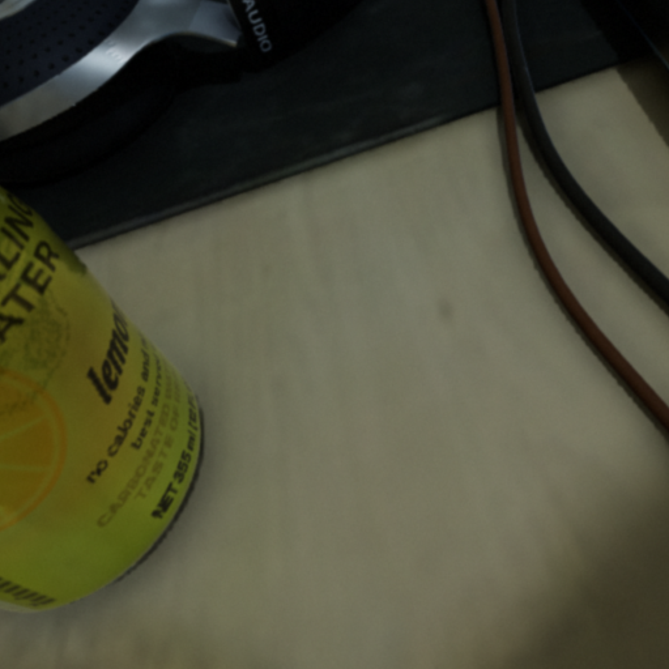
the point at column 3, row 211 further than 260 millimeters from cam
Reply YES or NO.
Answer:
NO
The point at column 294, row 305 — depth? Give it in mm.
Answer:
193
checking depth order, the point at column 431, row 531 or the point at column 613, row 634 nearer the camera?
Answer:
point at column 613, row 634
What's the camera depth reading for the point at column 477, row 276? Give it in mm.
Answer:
175
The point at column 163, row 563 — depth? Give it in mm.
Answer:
163
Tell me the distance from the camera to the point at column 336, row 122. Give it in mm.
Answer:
228
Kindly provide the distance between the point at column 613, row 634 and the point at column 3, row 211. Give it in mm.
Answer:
135
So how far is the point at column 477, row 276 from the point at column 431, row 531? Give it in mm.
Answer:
69
